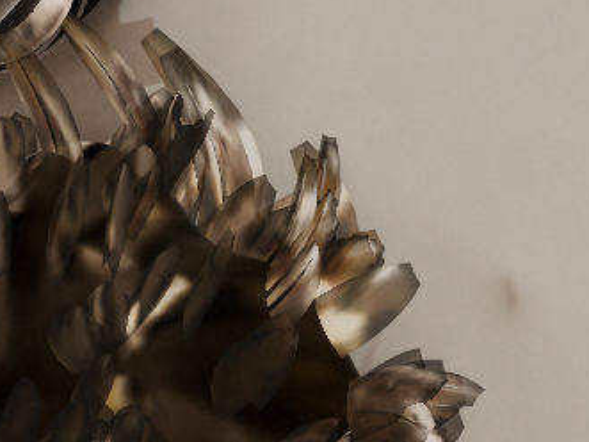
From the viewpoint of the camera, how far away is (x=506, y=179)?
93.6cm

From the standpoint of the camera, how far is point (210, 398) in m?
0.869

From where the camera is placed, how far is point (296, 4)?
947 mm

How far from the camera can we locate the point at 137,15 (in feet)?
3.129

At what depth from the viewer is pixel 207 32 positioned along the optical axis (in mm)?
950

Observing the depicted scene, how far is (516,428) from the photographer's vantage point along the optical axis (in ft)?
3.059

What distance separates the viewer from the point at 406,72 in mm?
942

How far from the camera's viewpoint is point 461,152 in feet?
3.078
